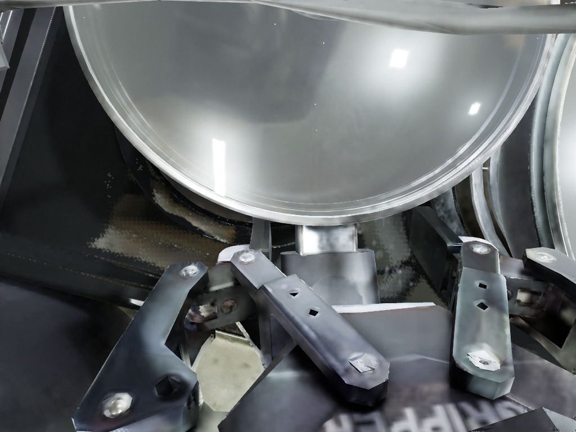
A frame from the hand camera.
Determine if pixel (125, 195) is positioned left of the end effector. Yes
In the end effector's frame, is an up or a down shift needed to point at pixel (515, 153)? For pointing at pixel (515, 153), the required vertical shift in the gripper's frame is up.
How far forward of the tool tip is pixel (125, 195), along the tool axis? Roughly 6.3 centimeters ahead of the tips.
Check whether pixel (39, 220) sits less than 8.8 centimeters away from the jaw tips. No
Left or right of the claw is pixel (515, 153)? Confirmed: right.
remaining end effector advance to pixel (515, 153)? 2.6 centimeters or so.
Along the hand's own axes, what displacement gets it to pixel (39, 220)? Move the gripper 17.6 centimeters left, 2.2 centimeters down and 5.6 centimeters forward.
